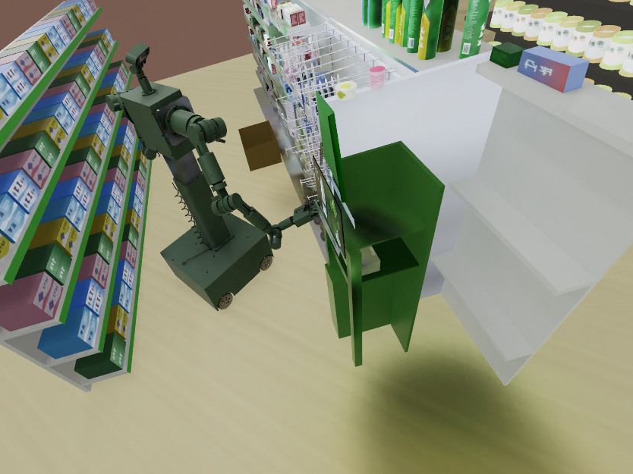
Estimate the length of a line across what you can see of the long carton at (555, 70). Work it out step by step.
Real span ≈ 17.6 cm
Edge pixels: (520, 59), (584, 79)
Apparent span = √((584 - 520)² + (79 - 59)²) = 67 px
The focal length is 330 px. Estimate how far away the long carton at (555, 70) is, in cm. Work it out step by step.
Distance = focal length · real span / apparent span = 330 · 17.6 / 67 = 86.7 cm
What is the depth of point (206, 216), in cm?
207.3
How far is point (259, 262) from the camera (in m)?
2.35
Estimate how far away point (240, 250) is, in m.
2.21
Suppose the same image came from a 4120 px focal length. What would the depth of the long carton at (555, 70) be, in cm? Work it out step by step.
Distance = focal length · real span / apparent span = 4120 · 17.6 / 67 = 1082.3 cm
